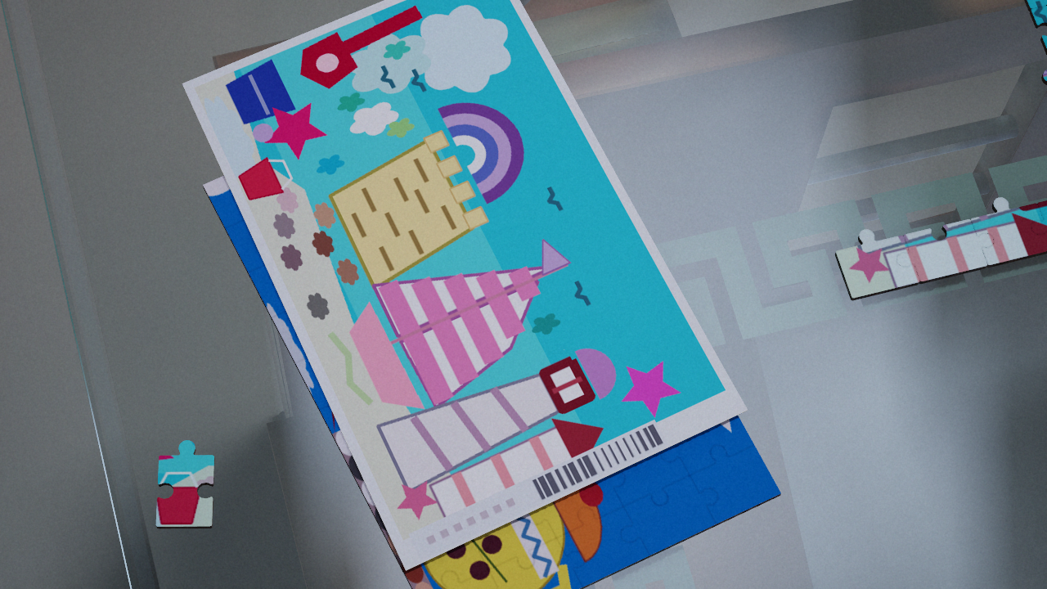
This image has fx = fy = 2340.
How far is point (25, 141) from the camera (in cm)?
115.1
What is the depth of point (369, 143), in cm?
67.6
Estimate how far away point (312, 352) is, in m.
0.650
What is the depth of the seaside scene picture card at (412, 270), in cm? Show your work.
Physical span ≈ 10.3 cm
Endpoints: (293, 327), (616, 175)
Span in pixels = sqrt((616 - 293)^2 + (327 - 175)^2) = 357 px
Depth = focal length * physical span / span in pixels = 2340 * 10.3 / 357 = 67.5 cm
